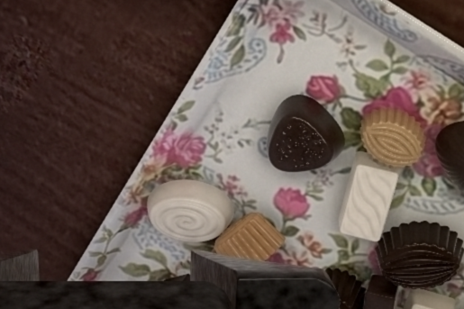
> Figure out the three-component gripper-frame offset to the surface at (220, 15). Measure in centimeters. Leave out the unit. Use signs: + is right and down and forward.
4.2, -6.3, 11.3
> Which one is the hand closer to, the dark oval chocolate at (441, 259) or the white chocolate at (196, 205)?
white chocolate
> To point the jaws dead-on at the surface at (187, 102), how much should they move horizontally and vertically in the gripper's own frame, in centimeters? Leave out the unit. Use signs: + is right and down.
2.8, -2.7
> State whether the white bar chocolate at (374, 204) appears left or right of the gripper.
right
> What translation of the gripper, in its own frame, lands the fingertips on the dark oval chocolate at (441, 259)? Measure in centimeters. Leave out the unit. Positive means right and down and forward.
12.9, 2.9, 7.0
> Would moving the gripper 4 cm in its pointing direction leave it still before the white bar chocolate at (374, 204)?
yes
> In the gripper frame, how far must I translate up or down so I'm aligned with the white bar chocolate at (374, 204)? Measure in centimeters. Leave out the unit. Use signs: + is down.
1.0
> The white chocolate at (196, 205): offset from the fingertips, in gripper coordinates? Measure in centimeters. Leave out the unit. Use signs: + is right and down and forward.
3.3, 1.9, 10.3
